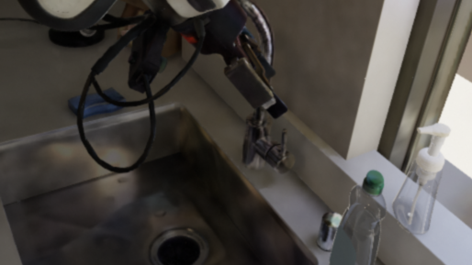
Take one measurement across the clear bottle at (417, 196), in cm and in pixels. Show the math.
Actual size ~ 6.1 cm
Edges: (397, 192), (435, 201)
Apparent size = sqrt((435 - 397)**2 + (201 - 192)**2) = 39 px
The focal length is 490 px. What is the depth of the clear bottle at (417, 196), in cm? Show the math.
Depth = focal length * actual size / apparent size = 490 * 6.1 / 39 = 76.6 cm
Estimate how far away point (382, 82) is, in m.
0.85
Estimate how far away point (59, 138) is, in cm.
105.5
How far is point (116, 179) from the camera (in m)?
1.17
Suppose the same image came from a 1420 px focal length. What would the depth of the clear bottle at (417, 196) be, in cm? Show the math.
Depth = focal length * actual size / apparent size = 1420 * 6.1 / 39 = 222.1 cm
